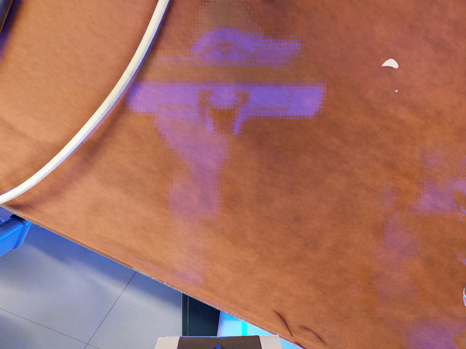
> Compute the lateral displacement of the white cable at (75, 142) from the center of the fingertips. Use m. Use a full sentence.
Relative to the jaws, the side-to-side position of the white cable at (75, 142) is 0.072 m left.
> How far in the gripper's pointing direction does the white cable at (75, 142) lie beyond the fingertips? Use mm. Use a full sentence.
Moving straight along its axis, the tool tip reaches the level of the white cable at (75, 142) after 88 mm.
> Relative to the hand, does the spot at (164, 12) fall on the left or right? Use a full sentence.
To grasp the spot at (164, 12), the jaws have to slide left.
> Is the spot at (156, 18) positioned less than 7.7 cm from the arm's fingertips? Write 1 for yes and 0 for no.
0
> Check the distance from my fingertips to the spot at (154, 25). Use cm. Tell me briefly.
The spot at (154, 25) sits 13.8 cm from the gripper's fingertips.
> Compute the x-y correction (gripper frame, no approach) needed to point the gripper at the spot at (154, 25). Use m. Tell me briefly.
Move 0.030 m left and 0.111 m up.
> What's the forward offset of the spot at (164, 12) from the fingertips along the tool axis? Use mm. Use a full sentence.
Looking down the gripper's axis, the fingertips are behind the spot at (164, 12) by 77 mm.
